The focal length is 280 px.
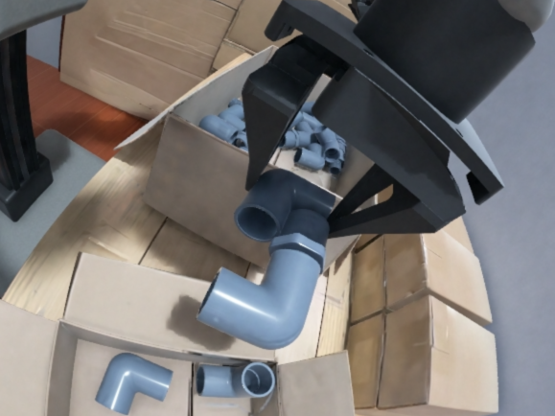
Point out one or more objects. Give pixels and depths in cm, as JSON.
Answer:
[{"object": "carton", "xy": [460, 352], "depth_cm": 19.0}, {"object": "gray elbow fitting", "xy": [259, 218], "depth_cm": 16.0}]

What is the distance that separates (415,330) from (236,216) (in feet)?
0.599

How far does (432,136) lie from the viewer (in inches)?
3.02

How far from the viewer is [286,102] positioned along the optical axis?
88 millimetres

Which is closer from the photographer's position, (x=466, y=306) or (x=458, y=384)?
(x=458, y=384)

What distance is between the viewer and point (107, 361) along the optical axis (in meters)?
0.160

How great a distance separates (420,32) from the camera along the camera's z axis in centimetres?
6.3

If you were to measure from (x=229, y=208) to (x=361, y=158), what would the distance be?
8.67 inches

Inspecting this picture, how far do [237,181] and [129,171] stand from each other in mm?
137

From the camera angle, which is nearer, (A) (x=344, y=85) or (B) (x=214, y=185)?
(A) (x=344, y=85)

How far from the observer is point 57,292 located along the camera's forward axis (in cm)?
17.1

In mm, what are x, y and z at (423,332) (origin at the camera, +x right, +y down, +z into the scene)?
(122, 103, 193)

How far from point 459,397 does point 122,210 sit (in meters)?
0.357

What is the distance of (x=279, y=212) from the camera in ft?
0.453

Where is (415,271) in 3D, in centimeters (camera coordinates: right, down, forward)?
(13.5, 6.2, 24.3)

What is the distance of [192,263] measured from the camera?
0.252 metres

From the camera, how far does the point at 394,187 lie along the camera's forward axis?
117 millimetres

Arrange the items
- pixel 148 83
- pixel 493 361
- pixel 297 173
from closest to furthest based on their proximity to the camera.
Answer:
1. pixel 493 361
2. pixel 297 173
3. pixel 148 83
